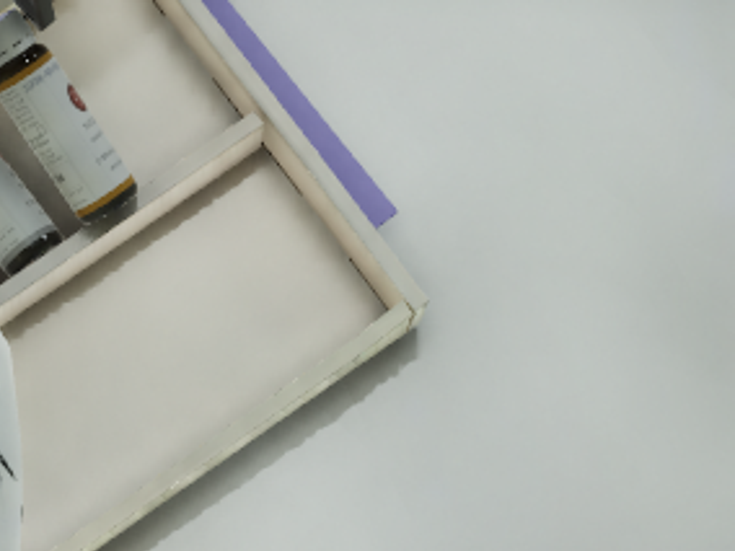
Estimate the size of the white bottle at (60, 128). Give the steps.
Real size ≈ 6.4 cm
Edge pixels: (13, 57), (114, 209)
Size in the image = √((114 − 13)² + (209 − 57)²) = 182 px
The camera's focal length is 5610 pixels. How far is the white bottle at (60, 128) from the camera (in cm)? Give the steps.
Distance = focal length × real size / size in the image = 5610 × 6.4 / 182 = 197.3 cm
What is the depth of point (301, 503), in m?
1.98
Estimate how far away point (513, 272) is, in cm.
200.4
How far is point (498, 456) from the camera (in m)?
1.99
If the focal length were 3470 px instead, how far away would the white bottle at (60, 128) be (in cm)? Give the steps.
Distance = focal length × real size / size in the image = 3470 × 6.4 / 182 = 122.0 cm
